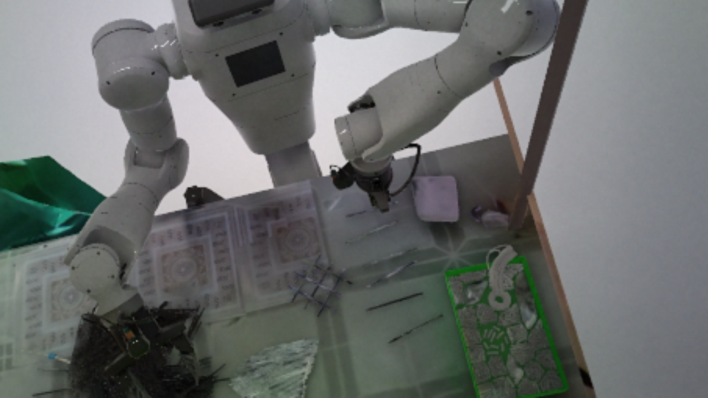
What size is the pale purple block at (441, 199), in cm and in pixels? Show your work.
Actual size ≈ 8.8 cm
Opposite edges: (414, 199), (457, 199)
Apparent size = 457 − 414 = 43 px
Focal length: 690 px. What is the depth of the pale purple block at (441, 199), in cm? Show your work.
Depth = focal length × actual size / apparent size = 690 × 8.8 / 43 = 141.2 cm
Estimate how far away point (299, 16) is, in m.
1.09
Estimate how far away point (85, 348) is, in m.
1.37
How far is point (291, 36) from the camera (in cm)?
111.1
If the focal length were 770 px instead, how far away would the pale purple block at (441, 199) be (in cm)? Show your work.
Depth = focal length × actual size / apparent size = 770 × 8.8 / 43 = 157.6 cm
